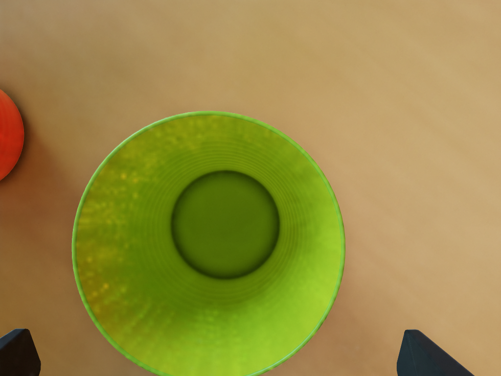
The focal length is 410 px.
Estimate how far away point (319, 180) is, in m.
0.118
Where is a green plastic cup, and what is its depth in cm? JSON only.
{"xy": [259, 216], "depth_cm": 19.4}
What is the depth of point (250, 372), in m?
0.116
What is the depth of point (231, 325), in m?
0.145
